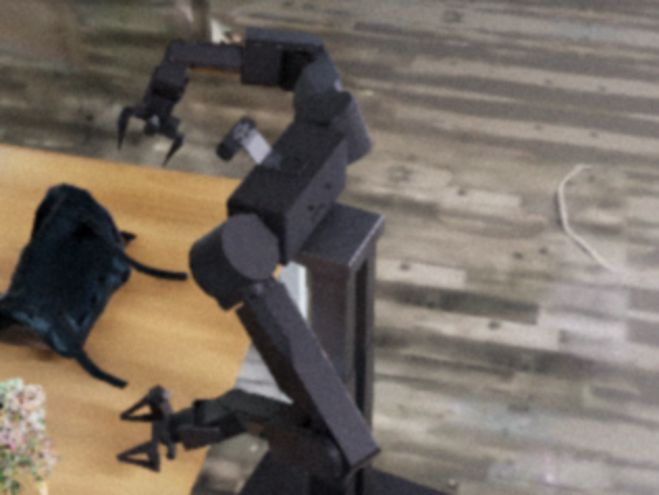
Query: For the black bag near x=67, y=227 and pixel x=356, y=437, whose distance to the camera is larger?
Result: the black bag near x=67, y=227
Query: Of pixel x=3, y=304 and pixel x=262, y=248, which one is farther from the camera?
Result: pixel x=3, y=304
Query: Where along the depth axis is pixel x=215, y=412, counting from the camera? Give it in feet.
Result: 8.6 feet
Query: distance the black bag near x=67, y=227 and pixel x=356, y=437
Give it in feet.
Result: 3.1 feet
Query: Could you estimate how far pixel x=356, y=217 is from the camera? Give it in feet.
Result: 8.7 feet
